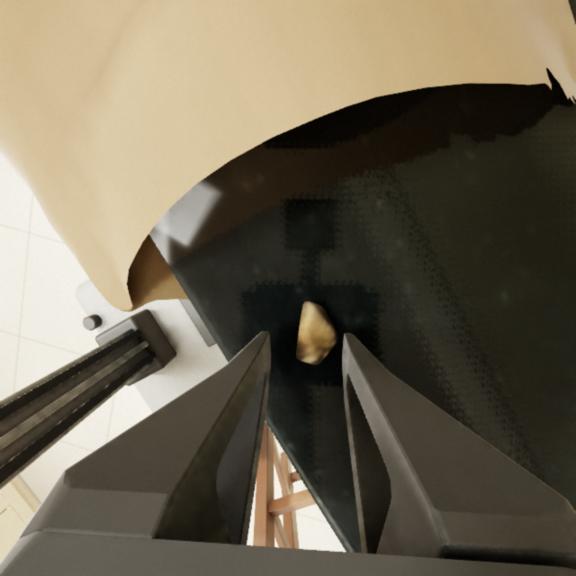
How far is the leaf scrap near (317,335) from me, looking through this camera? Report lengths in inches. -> Roughly 4.6 in from the viewpoint.
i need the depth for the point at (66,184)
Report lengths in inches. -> 3.7 in from the camera.
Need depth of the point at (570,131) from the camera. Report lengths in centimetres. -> Depth: 10.4 cm.
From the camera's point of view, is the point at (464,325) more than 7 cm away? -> Yes.
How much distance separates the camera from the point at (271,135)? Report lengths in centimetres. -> Maybe 6.1 cm.
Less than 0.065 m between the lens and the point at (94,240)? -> No.
